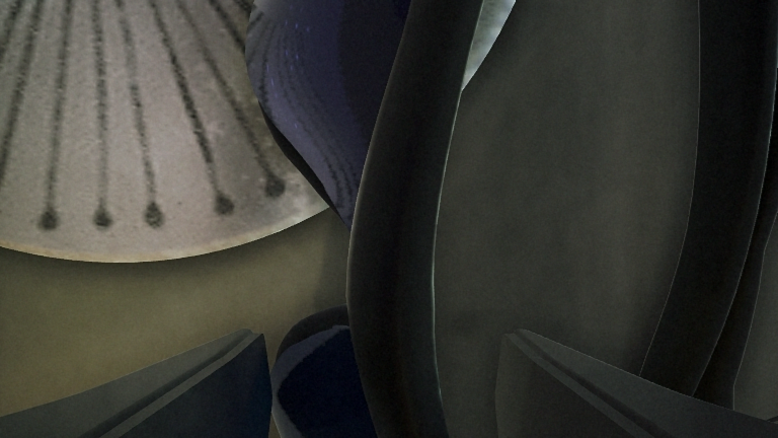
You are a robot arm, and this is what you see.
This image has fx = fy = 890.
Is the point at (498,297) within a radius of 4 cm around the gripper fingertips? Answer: yes
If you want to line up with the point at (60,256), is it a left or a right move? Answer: left
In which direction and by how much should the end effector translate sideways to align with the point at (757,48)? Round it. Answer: right: 4 cm
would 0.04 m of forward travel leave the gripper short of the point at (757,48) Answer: no
